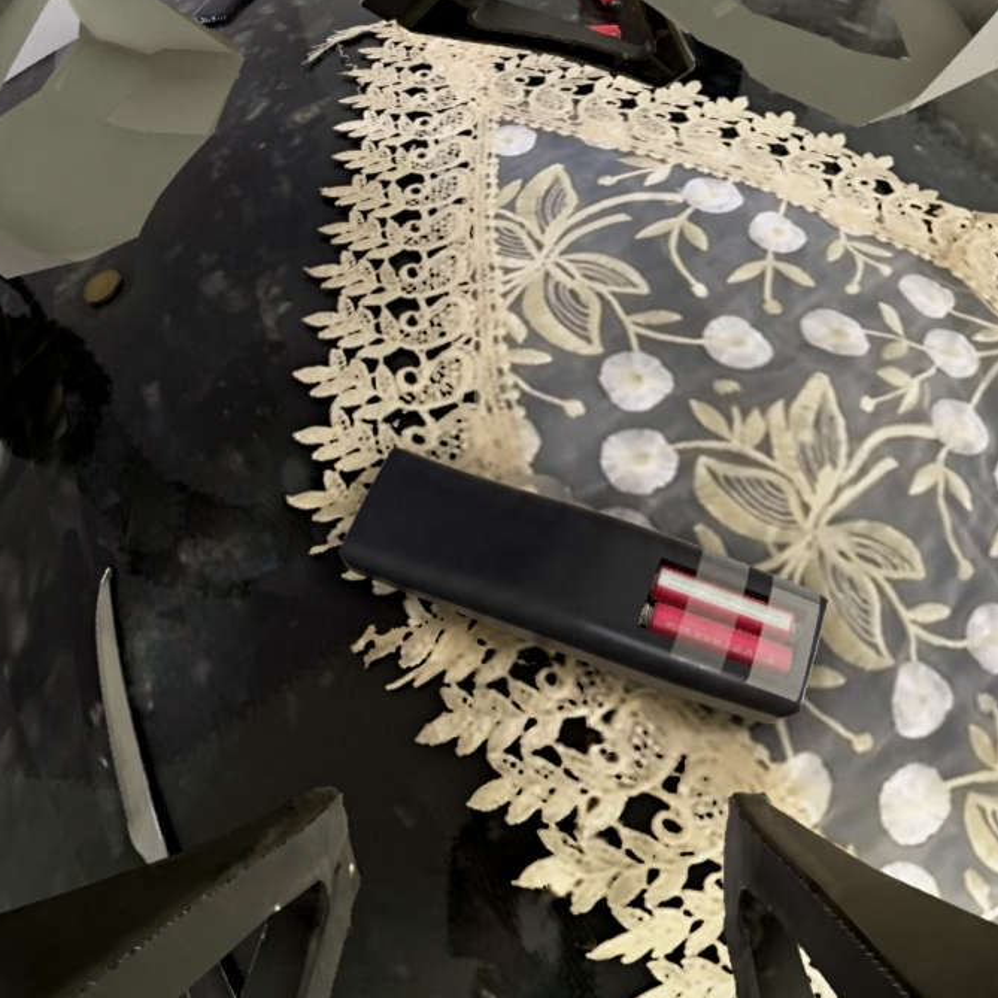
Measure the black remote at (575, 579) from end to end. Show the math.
True size ≈ 14.6 cm
Opposite edges: (362, 502), (812, 666)
Size in the image = √((812 - 362)² + (666 - 502)²) = 479 px
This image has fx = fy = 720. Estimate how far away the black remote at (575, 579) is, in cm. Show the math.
Distance from the camera = focal length × true size / size in the image = 720 × 14.6 / 479 = 21.9 cm
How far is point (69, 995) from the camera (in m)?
0.033
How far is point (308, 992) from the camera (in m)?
0.071
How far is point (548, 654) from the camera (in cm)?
22.1
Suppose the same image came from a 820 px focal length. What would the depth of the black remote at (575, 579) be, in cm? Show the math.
Distance from the camera = focal length × true size / size in the image = 820 × 14.6 / 479 = 25.0 cm
